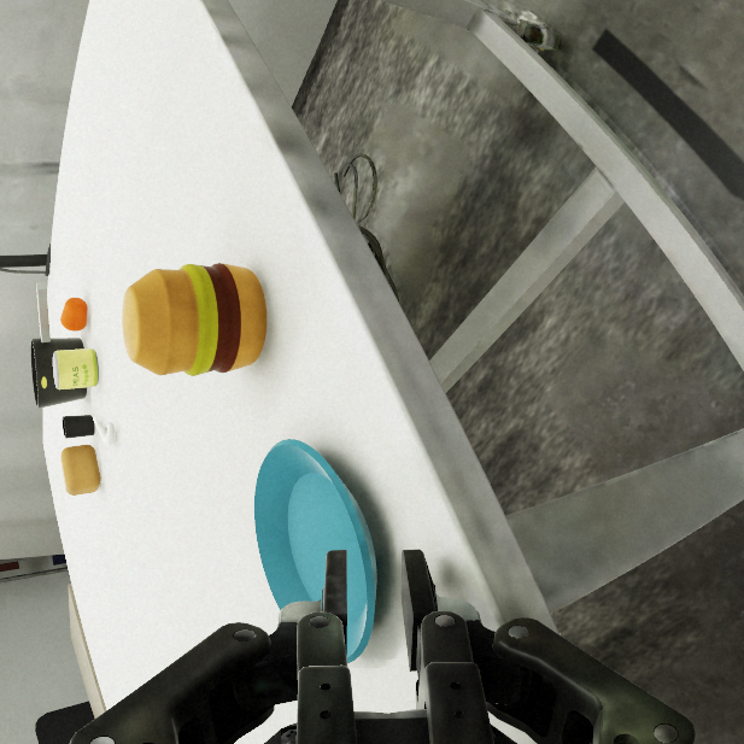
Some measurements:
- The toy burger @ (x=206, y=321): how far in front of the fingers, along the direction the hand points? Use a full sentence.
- To be level with the toy burger @ (x=206, y=321), the gripper must still advance 8.9 centimetres.
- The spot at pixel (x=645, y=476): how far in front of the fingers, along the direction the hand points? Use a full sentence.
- To be level with the spot at pixel (x=645, y=476), the gripper must still advance 14.0 centimetres.
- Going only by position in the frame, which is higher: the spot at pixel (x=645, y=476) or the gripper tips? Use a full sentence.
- In the frame, the spot at pixel (x=645, y=476) appears higher than the gripper tips.
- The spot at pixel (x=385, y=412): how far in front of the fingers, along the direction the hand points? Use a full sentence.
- To be level with the spot at pixel (x=385, y=412), the gripper must still advance 3.1 centimetres.
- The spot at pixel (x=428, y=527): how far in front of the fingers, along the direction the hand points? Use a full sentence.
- To be level with the spot at pixel (x=428, y=527), the gripper must still advance 0.7 centimetres.
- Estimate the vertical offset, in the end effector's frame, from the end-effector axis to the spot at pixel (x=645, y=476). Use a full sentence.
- The up/down move of the end effector in its own frame that lines it up with the spot at pixel (x=645, y=476) is 2.5 centimetres down.
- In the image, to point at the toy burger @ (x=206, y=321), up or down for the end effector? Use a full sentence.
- In the gripper's camera frame, the direction toward the toy burger @ (x=206, y=321) is up.
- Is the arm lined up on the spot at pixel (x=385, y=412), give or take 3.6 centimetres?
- No.
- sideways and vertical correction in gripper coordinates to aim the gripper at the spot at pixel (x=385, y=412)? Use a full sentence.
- Aligning the claw with the spot at pixel (x=385, y=412) in the end effector's frame takes 0.4 centimetres right and 4.7 centimetres up.
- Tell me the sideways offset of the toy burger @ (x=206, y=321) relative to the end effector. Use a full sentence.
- The left/right gap between the gripper fingers and the toy burger @ (x=206, y=321) measures 7.0 centimetres left.
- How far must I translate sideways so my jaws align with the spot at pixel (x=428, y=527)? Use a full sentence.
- Measured sideways from the fingers, the position of the spot at pixel (x=428, y=527) is 1.8 centimetres right.
